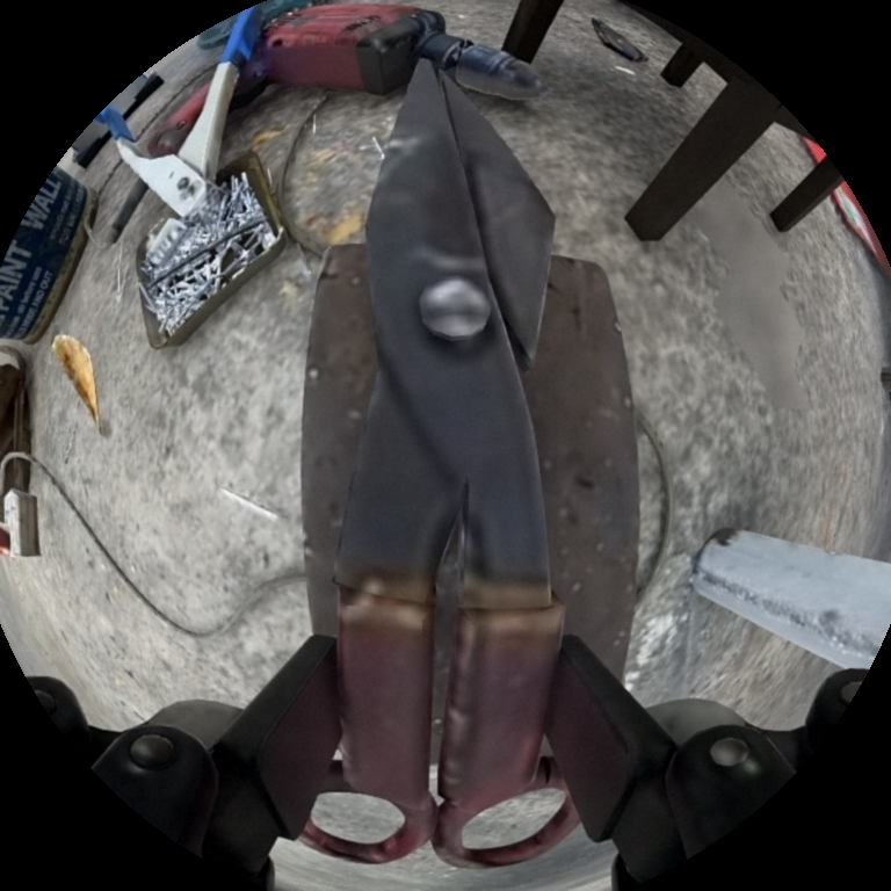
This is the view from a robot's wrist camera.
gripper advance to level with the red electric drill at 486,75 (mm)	19
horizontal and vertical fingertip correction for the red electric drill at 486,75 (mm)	25 right, then 273 up
